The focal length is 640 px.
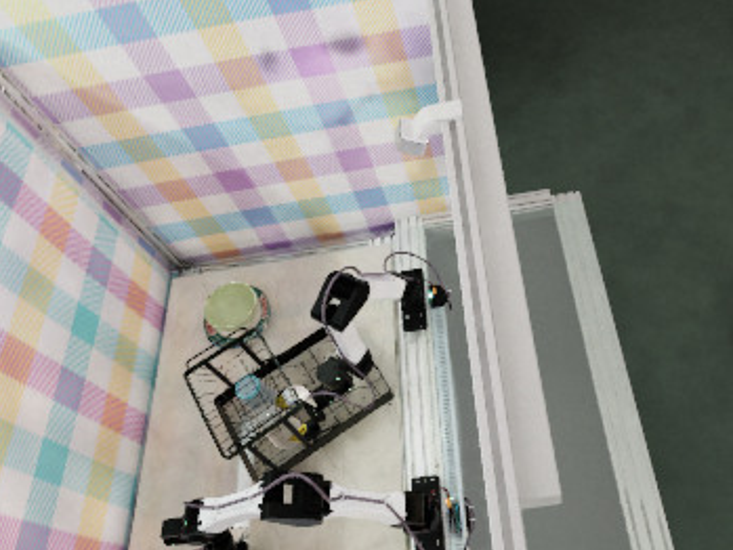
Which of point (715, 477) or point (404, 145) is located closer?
point (404, 145)

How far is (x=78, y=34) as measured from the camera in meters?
1.50

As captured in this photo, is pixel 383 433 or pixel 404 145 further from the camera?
pixel 383 433

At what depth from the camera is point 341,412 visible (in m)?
1.75

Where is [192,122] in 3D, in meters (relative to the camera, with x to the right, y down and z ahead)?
(-0.434, -0.388, 1.712)

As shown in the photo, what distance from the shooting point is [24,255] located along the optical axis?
158.3cm

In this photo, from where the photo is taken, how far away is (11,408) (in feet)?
4.84

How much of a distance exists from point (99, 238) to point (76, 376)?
39.4 cm

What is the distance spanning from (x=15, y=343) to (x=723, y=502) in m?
2.12

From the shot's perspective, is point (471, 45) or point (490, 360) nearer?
point (490, 360)

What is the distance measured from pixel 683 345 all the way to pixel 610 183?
0.86 meters

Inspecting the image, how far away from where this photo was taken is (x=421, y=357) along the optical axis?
1.77 m

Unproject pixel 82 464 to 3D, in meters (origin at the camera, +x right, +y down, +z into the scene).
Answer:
(-0.665, 0.454, 1.651)

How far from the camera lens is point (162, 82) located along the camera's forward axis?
5.258 ft

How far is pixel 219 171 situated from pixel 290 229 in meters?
0.32

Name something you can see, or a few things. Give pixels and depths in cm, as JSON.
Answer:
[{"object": "light green bowl", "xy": [234, 307], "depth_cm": 200.3}, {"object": "black dish rack", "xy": [343, 427], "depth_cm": 167.2}]

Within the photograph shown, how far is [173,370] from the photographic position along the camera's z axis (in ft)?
6.46

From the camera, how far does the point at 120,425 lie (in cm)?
181.2
